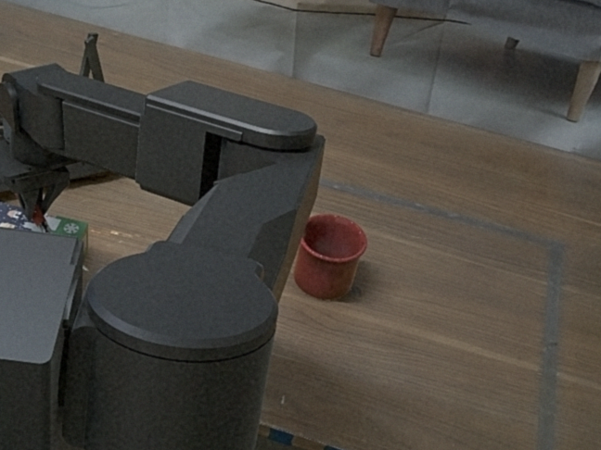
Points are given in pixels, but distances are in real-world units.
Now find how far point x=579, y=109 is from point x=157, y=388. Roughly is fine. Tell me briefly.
Approximately 4 feet.
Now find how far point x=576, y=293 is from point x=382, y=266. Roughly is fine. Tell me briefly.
Approximately 1 foot.
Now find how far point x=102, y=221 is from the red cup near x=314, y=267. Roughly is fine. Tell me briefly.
Approximately 1 foot.
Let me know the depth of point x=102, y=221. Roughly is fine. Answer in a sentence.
It's about 5 feet away.
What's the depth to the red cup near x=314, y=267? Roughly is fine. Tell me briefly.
4 feet.
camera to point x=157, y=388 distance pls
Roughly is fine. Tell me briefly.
Approximately 2 feet.
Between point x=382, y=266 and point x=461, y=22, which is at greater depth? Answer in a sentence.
Point x=461, y=22 is the more distant one.
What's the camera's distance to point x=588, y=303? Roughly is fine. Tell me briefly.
5 feet or so.
